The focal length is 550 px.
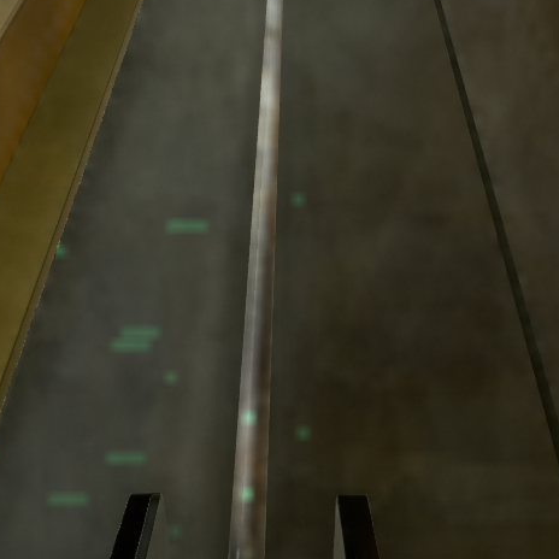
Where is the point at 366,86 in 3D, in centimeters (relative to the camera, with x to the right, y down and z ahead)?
(4.8, -10.6, 30.0)

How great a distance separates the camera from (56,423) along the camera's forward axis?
0.545 ft

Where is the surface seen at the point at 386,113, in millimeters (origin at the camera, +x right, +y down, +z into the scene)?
(56, -87, 289)

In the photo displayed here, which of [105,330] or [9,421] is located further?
[105,330]

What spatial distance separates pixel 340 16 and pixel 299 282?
20.7cm

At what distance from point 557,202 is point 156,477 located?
229 millimetres

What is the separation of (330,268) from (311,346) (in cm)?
3.8

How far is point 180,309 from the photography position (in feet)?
0.65

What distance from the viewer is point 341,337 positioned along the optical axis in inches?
8.03

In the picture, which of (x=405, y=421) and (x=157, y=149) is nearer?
(x=405, y=421)

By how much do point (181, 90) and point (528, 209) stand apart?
0.585ft

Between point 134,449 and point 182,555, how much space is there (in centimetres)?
3.3

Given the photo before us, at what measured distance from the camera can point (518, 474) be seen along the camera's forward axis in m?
0.19

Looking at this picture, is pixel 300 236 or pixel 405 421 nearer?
pixel 405 421

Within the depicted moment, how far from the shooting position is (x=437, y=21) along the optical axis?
360 mm

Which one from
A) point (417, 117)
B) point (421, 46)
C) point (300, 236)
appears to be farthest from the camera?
point (421, 46)

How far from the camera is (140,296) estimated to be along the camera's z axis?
19.7 cm

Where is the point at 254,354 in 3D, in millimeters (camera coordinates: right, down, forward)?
(-7, 21, 153)

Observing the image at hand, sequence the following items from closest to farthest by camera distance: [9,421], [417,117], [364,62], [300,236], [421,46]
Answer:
[9,421] < [300,236] < [417,117] < [364,62] < [421,46]

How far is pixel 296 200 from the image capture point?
240 mm

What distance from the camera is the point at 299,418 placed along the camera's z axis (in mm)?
183

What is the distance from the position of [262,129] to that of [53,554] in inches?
6.20

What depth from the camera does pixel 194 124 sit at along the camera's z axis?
25.5 cm
